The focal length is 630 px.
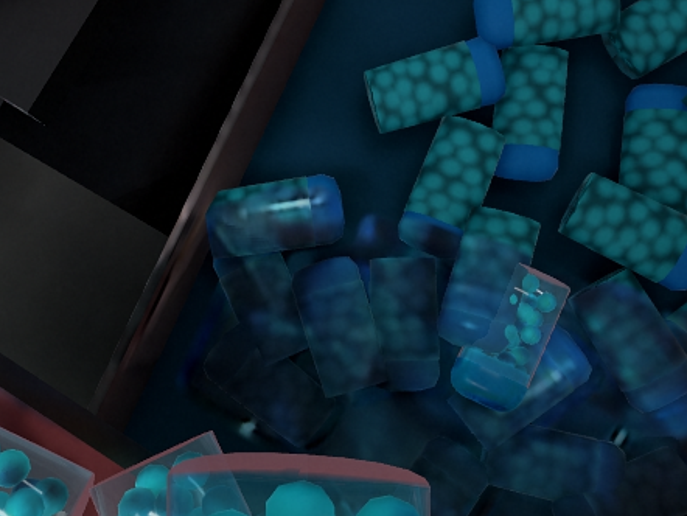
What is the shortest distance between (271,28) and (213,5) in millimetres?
42

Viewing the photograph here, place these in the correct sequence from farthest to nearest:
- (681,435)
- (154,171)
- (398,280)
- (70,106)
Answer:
(681,435), (398,280), (154,171), (70,106)

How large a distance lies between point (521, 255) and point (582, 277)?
0.197ft

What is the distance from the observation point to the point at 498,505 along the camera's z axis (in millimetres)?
342

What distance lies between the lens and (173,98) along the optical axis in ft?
0.923

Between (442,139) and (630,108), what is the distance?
10.3 cm

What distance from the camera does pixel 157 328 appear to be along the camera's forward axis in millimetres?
320

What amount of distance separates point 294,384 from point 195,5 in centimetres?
18.9

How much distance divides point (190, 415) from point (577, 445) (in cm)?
20.7

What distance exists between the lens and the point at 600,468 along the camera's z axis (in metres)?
0.324

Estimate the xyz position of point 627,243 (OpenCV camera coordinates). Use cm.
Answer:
(13.7, -0.7, 32.3)

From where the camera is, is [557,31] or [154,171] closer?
[154,171]

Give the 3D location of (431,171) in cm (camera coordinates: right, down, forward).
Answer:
(4.4, -4.3, 33.0)

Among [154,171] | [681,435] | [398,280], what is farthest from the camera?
[681,435]

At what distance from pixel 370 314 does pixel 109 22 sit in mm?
195

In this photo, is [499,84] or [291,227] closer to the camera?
[291,227]

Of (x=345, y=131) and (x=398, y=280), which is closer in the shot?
(x=398, y=280)

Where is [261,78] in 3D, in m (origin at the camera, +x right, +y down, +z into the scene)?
(-0.040, -0.087, 0.309)

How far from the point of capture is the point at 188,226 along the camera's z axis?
29.6 cm

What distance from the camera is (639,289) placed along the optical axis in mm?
331

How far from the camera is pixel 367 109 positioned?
0.365 metres

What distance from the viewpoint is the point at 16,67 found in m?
0.164

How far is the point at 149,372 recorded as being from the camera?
34.4 centimetres
